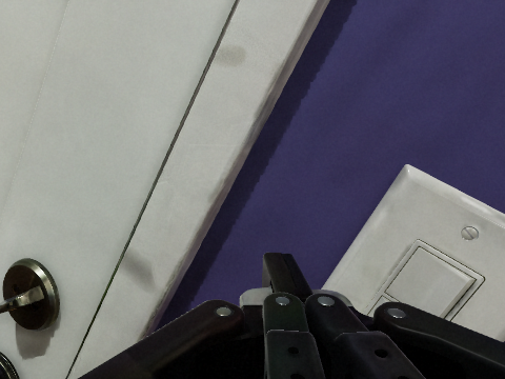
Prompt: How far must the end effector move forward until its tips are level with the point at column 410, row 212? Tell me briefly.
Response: 1.6 inches ahead.

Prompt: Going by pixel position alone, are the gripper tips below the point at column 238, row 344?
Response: No.

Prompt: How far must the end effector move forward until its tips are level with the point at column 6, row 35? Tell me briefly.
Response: 8.3 inches ahead.

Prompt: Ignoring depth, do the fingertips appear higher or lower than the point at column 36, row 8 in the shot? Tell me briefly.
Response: The fingertips are lower in the shot.

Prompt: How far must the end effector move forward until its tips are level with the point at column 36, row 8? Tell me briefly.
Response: 7.7 inches ahead.

